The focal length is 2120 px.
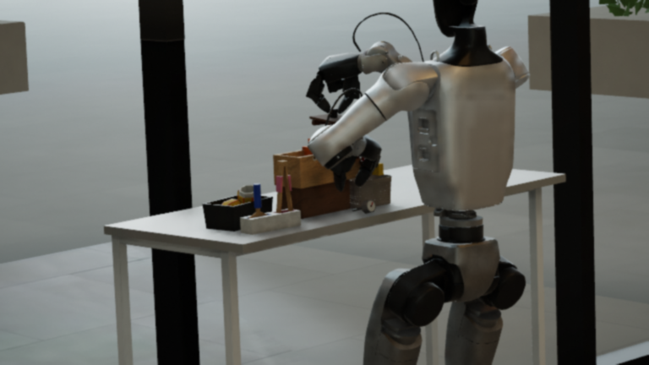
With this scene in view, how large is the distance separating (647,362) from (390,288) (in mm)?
1848

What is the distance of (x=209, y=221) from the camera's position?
428.5cm

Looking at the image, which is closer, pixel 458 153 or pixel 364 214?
pixel 458 153

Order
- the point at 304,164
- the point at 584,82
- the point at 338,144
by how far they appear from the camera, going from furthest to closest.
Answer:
the point at 584,82
the point at 304,164
the point at 338,144

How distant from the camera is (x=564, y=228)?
18.192ft

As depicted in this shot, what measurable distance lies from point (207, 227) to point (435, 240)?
479 millimetres

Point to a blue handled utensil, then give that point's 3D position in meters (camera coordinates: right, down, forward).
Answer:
[258,200], at (-0.132, 0.036, 4.221)

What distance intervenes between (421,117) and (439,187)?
14.0 centimetres

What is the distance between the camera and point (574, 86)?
17.890 ft

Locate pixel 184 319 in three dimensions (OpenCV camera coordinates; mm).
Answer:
(-304, 299, 4599)

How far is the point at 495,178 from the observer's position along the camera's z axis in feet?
13.521

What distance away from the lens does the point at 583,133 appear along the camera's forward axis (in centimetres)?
547.3

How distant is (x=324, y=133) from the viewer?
4.000 metres

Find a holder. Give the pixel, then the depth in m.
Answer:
[273, 220], 4.235 m

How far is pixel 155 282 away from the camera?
15.217 ft

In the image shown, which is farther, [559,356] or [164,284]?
[559,356]

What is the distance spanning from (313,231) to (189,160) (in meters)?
0.441

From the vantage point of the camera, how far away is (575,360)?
5579 millimetres

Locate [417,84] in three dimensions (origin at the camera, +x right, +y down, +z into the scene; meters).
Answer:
(0.176, -0.186, 3.988)
